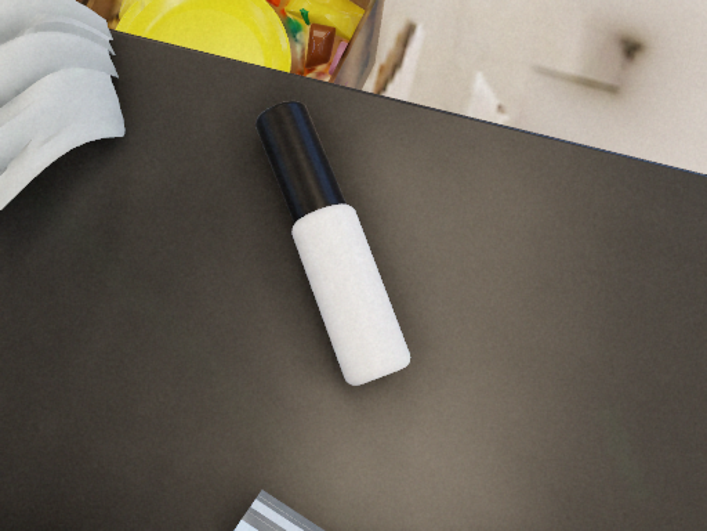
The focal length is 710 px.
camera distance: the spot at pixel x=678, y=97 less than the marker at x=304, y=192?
no

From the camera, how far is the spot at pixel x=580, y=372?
about 0.195 m

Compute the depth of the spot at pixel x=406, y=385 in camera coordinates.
about 0.193 m

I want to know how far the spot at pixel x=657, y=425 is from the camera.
about 0.193 m

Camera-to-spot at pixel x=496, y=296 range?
about 0.198 m

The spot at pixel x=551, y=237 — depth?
about 0.201 m

